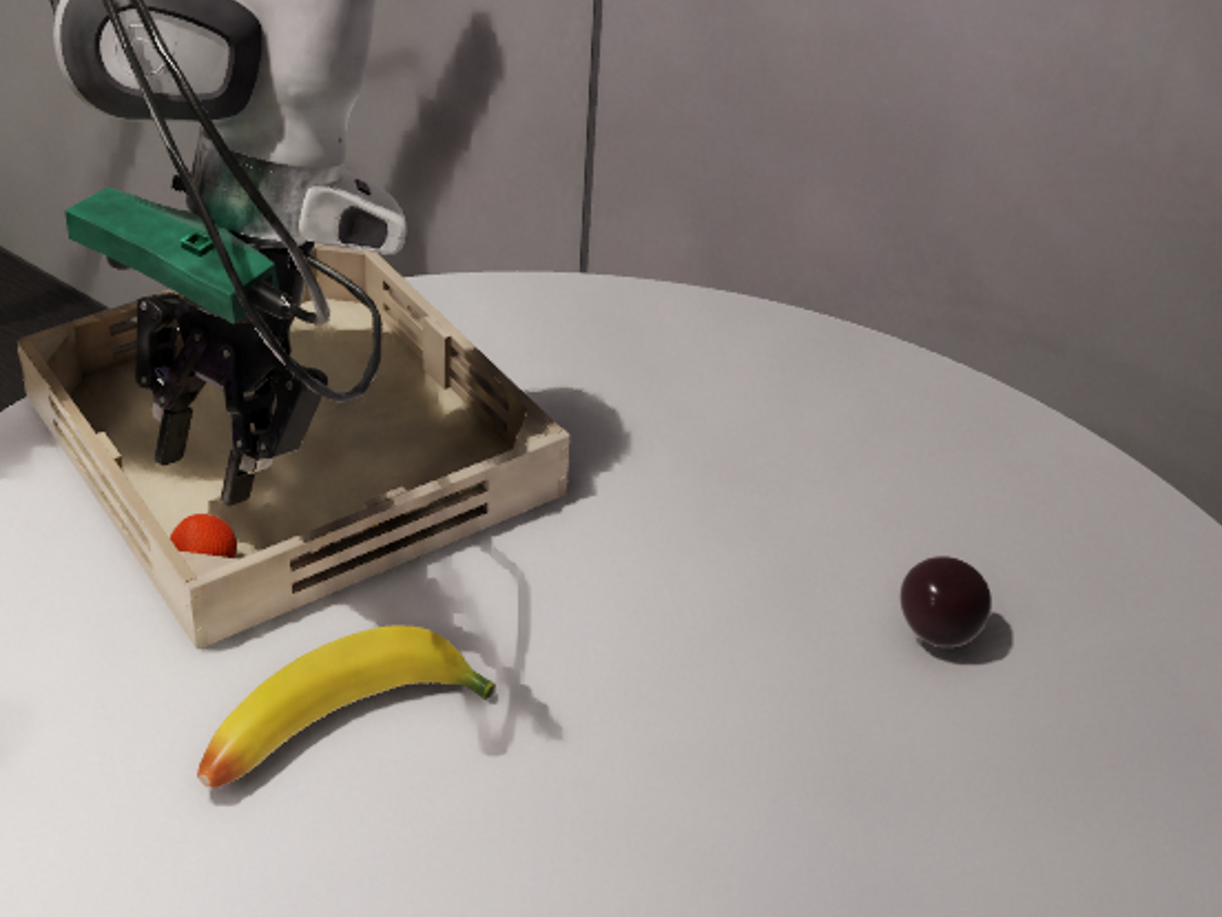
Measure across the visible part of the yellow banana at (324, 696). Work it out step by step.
Real span: about 15.5 cm
Endpoints: (214, 733), (460, 653)
Apparent span = sqrt((460 - 214)^2 + (733 - 653)^2) = 259 px
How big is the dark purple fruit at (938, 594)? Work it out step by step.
Real span: about 5.4 cm
Endpoints: (912, 568), (978, 634)
Apparent span = sqrt((978 - 912)^2 + (634 - 568)^2) = 93 px
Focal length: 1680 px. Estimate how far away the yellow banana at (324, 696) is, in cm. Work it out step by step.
Depth = focal length * real span / apparent span = 1680 * 15.5 / 259 = 100.5 cm
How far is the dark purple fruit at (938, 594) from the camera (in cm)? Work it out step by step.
Depth = focal length * real span / apparent span = 1680 * 5.4 / 93 = 97.5 cm
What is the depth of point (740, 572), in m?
1.099
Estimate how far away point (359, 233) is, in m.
0.992
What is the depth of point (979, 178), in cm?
148.0
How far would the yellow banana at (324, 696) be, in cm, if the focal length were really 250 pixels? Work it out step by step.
Depth = focal length * real span / apparent span = 250 * 15.5 / 259 = 15.0 cm
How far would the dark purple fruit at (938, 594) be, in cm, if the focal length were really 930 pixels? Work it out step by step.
Depth = focal length * real span / apparent span = 930 * 5.4 / 93 = 54.0 cm
